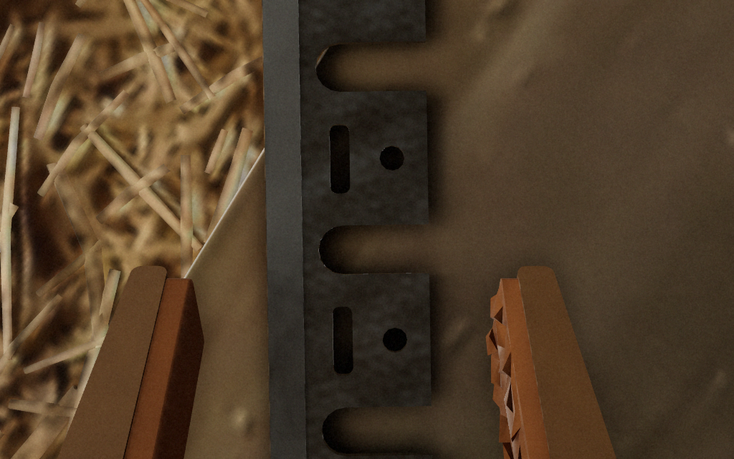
distance from camera to the loose wood shaving at (115, 275)?
19.8cm
Checking: how far is the grey slotted planer blade at (299, 424) from the loose wood shaving at (115, 275)?
8.4cm
how far the surface at (336, 343) from the surface at (318, 290)
1.0cm
what is distance of the surface at (5, 82) to the camera
19.9cm
How far does the surface at (5, 82) sit from the surface at (336, 175)?
10.4cm
In this picture, how far from the camera is the grey slotted planer blade at (299, 424)?
13.2cm
How far away does the surface at (336, 175) sit from the point where this was shot?
13.5cm
